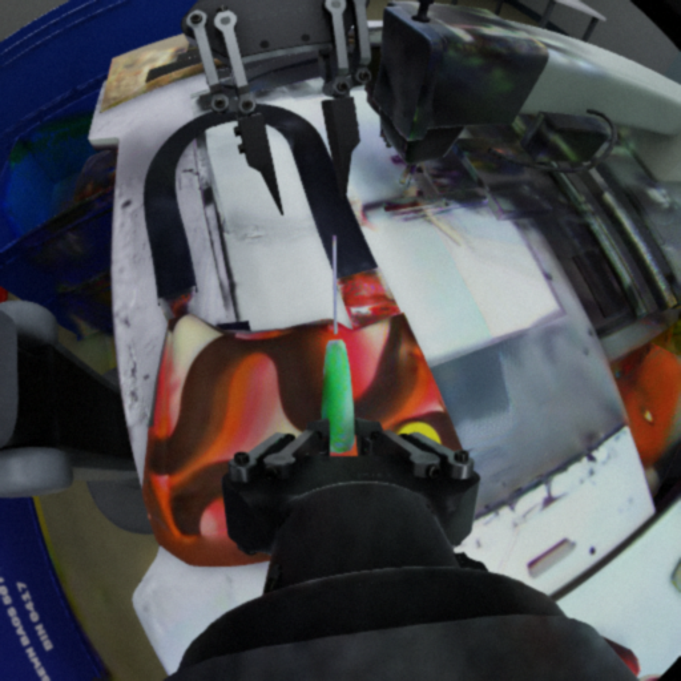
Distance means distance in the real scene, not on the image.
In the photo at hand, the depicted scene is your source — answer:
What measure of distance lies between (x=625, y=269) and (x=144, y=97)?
91.8cm

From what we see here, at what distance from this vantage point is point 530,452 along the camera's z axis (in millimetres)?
334

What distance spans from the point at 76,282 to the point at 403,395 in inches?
45.43

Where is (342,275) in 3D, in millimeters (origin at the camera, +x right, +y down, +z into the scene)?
(2, -72, 384)

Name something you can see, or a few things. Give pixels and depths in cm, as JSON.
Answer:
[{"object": "cardboard sheet", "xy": [129, 80], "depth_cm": 53.6}, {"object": "straps", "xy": [194, 53], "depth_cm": 55.5}]

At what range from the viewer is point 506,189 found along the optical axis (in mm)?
421

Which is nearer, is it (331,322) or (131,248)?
(331,322)

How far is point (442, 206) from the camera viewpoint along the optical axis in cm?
42.9

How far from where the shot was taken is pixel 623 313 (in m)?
0.40

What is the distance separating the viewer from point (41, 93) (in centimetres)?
76.4

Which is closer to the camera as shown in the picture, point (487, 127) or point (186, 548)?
point (186, 548)

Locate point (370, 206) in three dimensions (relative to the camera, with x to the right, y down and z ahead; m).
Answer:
(0.038, -0.170, 0.422)

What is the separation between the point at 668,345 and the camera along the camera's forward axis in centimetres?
43.3

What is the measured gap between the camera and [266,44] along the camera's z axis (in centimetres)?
12.0

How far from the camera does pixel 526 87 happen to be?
22.9 cm

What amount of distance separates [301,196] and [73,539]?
154.5 centimetres

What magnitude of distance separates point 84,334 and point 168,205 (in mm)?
1191

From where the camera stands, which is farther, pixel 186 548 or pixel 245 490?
pixel 186 548
